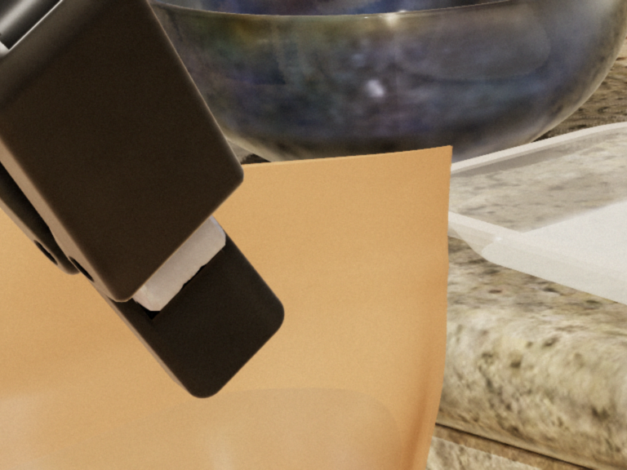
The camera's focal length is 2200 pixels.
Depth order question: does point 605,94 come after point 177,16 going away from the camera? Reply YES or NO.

YES.

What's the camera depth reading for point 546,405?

61.0 cm.

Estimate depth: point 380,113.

The camera is 74.7 cm from point 380,113.

